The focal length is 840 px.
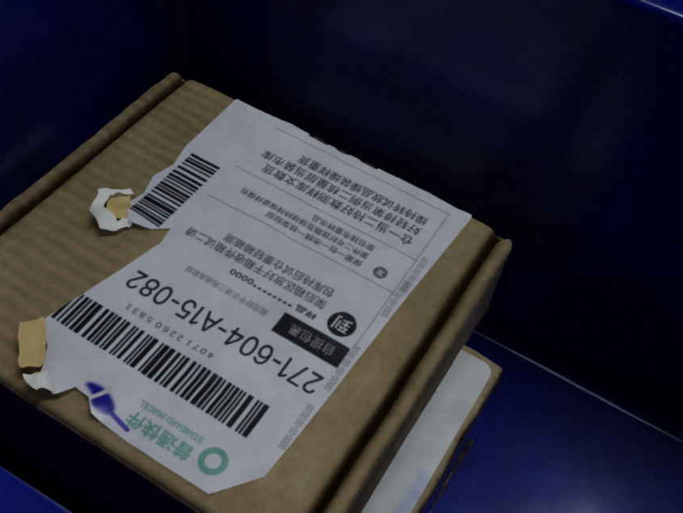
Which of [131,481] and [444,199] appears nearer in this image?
[131,481]

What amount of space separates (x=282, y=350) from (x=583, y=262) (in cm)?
10.6

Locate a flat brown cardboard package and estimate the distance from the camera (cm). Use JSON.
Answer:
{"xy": [161, 349], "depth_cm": 18.6}

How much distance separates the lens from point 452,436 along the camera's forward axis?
8.36 inches

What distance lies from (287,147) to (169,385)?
0.259 feet

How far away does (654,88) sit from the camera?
0.203 meters

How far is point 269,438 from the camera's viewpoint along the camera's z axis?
0.175 metres

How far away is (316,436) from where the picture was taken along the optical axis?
0.177m

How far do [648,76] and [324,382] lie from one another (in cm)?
10.6

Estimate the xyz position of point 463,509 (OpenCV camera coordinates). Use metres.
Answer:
(0.036, 0.074, 0.248)

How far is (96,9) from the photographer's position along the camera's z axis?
0.237m

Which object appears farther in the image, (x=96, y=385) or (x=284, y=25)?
(x=284, y=25)

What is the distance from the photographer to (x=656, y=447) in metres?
0.269

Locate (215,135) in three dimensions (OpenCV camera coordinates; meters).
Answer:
(-0.034, -0.033, 0.230)

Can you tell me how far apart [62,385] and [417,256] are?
0.089 m

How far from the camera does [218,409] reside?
0.584 ft

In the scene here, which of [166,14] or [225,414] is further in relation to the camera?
[166,14]

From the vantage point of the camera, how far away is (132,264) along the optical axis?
20.0 cm
